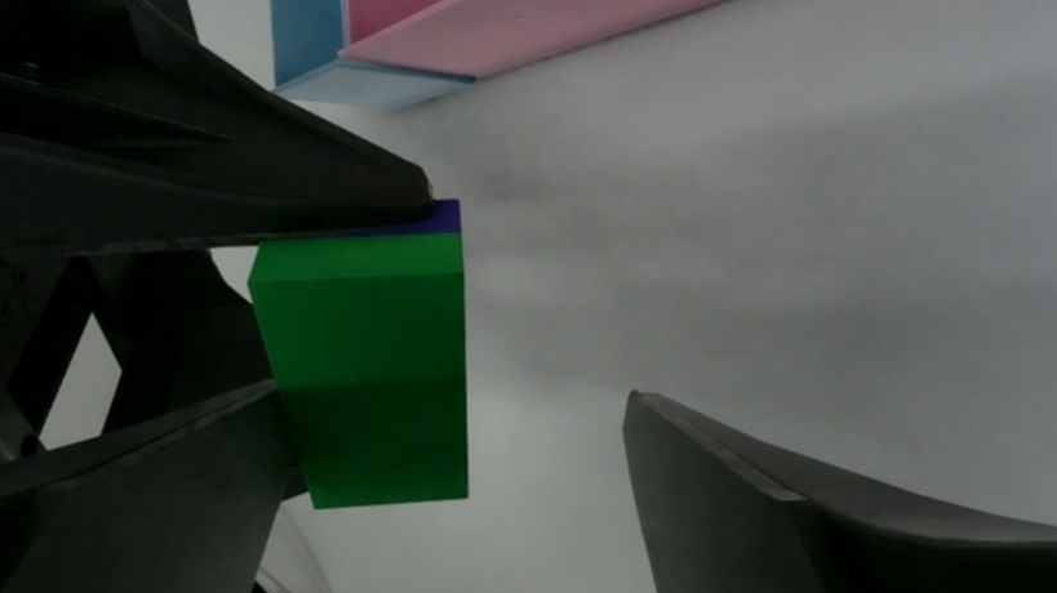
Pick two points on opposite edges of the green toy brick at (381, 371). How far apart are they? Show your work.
Physical size ≈ 3.2 cm
Edges: (273, 376), (465, 368)
Size in pixels = sqrt((465 - 273)^2 + (376 - 368)^2) = 192 px
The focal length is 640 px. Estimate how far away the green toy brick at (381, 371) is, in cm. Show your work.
Depth = focal length * physical size / size in pixels = 640 * 3.2 / 192 = 10.7 cm
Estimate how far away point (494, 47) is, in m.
0.266
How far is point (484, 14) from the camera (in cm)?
22.5
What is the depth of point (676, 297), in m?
0.240
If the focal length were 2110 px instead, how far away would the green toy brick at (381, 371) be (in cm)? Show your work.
Depth = focal length * physical size / size in pixels = 2110 * 3.2 / 192 = 35.2 cm
